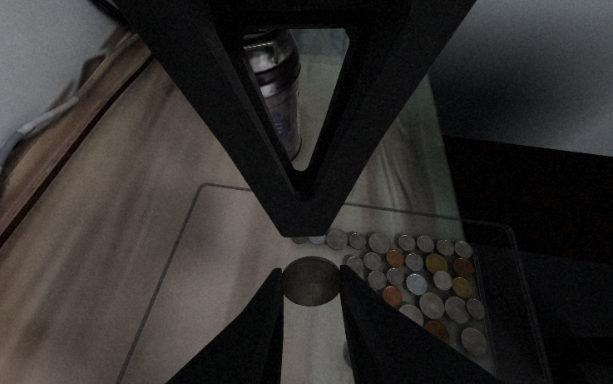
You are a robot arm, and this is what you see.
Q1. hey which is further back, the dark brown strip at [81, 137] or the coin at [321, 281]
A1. the dark brown strip

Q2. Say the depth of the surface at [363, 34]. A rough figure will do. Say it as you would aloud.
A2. seven centimetres

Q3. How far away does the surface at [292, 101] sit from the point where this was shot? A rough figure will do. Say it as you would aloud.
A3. twenty-six centimetres

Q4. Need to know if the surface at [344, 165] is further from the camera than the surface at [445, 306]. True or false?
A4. false

